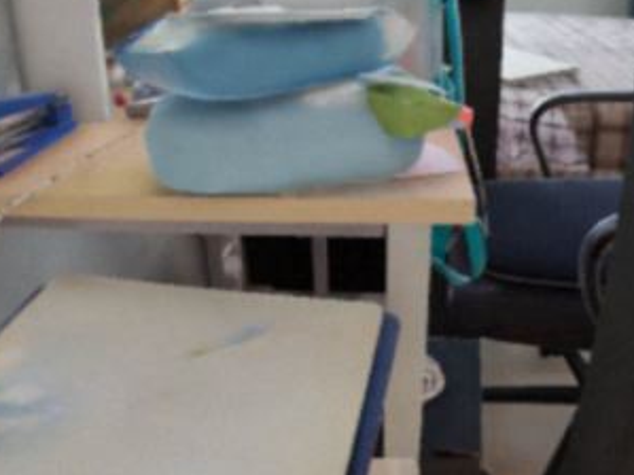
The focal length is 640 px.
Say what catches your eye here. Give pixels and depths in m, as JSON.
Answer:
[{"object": "blue stapler", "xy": [43, 109], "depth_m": 0.504}]

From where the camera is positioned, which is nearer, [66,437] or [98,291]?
[66,437]

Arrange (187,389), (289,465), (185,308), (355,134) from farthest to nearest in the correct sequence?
(185,308) > (355,134) > (187,389) > (289,465)

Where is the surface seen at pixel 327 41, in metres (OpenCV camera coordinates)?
(0.006, -0.116, 0.368)

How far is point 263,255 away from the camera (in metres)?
1.65

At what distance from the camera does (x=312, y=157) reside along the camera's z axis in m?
0.38

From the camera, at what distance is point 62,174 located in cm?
44.4

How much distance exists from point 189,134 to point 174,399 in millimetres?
152

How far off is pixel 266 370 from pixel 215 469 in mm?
78

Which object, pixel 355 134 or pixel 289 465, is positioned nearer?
pixel 289 465

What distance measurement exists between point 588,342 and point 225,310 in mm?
543

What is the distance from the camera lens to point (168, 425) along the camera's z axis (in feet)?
1.06

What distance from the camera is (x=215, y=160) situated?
14.90 inches

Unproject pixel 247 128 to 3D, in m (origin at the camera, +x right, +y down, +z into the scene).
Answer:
(-0.041, -0.064, 0.371)

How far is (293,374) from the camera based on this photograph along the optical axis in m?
0.36

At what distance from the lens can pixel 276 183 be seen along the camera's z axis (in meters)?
0.39

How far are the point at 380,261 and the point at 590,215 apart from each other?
2.413ft

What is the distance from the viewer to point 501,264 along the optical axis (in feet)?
2.67
